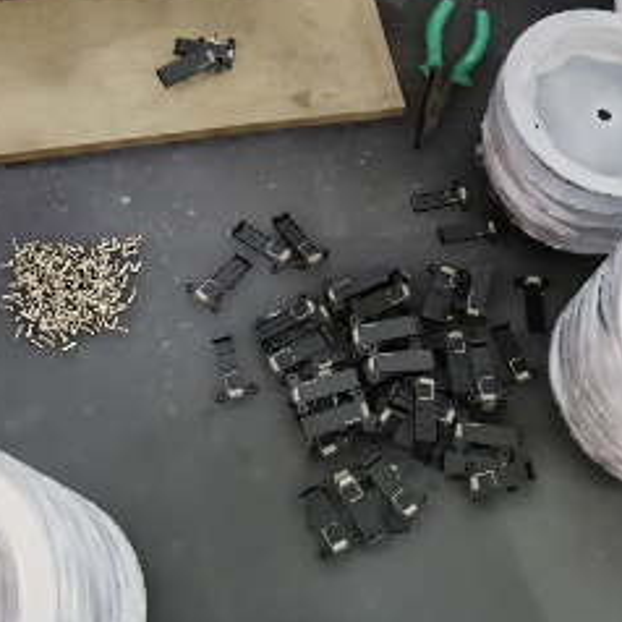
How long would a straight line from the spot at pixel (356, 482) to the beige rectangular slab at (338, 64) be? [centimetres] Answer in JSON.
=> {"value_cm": 36.3}
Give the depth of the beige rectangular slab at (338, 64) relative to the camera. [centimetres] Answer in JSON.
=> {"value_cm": 62.5}
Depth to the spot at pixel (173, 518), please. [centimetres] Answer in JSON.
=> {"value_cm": 48.9}
